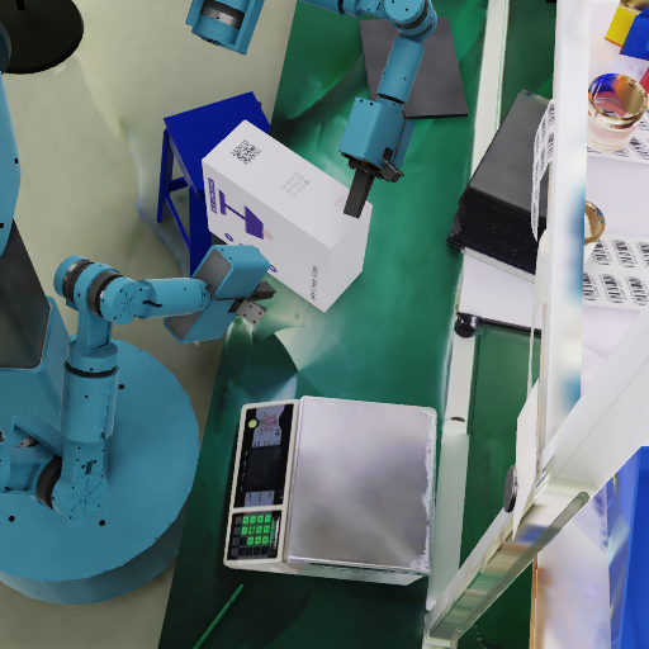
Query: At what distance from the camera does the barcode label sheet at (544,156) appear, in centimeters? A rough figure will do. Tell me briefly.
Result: About 126cm.
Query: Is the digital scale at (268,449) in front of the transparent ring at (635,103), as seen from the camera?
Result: No
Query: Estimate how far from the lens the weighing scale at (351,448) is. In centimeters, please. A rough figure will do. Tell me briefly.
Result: Somewhere near 152cm.
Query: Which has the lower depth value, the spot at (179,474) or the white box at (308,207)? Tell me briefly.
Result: The white box at (308,207), by the look of it.
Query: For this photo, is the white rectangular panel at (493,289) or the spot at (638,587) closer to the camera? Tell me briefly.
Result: It's the spot at (638,587).
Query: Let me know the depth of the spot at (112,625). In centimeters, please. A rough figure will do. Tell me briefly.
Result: Estimated at 222cm.
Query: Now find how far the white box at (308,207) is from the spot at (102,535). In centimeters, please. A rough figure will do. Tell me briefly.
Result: About 87cm apart.
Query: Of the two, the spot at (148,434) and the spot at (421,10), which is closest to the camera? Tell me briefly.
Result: The spot at (421,10) is closer to the camera.
